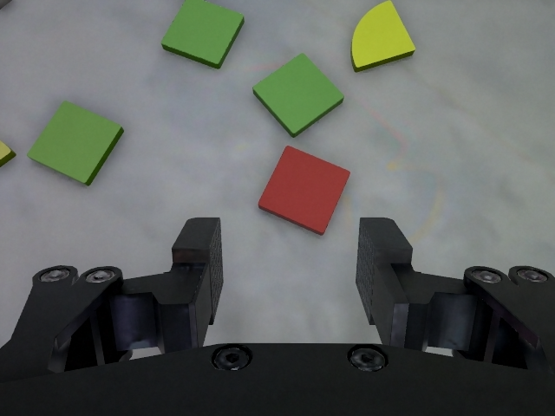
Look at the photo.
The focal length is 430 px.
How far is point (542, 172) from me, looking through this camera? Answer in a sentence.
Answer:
Point (542, 172) sits 6.4 inches from the camera.
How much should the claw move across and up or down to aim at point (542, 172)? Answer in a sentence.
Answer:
To point right at point (542, 172), I need to shift 3.8 inches to the right and 0.2 inches up.
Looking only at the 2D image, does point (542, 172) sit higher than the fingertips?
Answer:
Yes.
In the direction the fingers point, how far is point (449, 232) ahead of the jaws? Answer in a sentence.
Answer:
The approach depth from the fingertips to point (449, 232) is about 1.9 inches.
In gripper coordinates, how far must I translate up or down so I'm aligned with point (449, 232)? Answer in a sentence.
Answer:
The gripper's vertical error to point (449, 232), expressed in its own frame, is 0.6 inches down.
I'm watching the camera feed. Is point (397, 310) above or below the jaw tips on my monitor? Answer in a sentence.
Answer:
In the picture, point (397, 310) is below the jaw tips.
